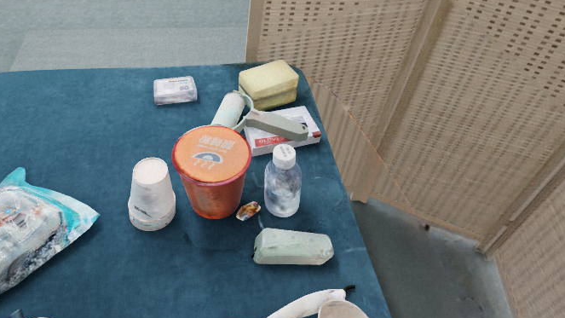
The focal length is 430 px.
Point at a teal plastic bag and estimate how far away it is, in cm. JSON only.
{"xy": [14, 249], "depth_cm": 59.0}
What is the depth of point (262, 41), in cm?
112.3
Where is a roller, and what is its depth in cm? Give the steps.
Location: (256, 119)
Edges: (219, 106), (308, 130)
Size in pixels = sqrt((308 - 219)^2 + (130 - 106)^2) = 92 px
Real size ≈ 18.0 cm
Distance = focal length * real size / size in pixels = 430 * 18.0 / 92 = 84.1 cm
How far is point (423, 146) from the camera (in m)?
1.358
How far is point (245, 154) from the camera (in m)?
0.642
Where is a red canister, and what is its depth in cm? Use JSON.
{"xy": [202, 198], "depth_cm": 64.0}
